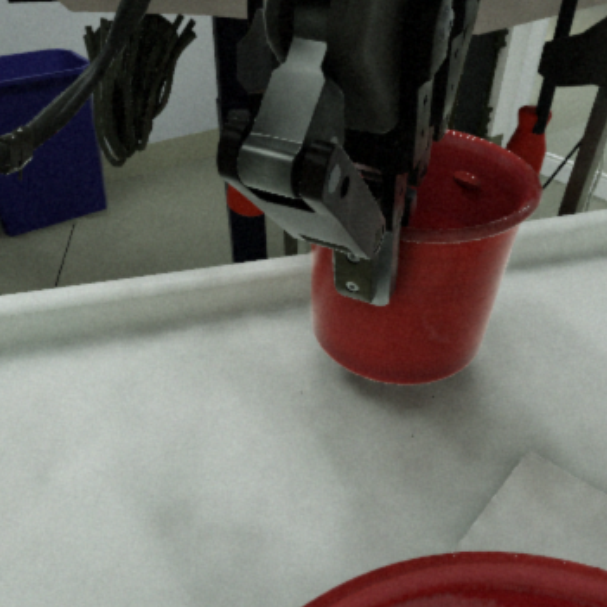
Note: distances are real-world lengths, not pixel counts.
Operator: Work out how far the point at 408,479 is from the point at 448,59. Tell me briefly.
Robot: Just about 5.9 inches.
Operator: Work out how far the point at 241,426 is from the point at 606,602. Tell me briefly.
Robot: Just about 6.0 inches.
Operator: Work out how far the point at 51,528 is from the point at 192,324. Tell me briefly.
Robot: Just about 4.9 inches.
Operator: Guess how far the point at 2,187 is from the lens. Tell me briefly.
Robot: Roughly 67.5 inches.
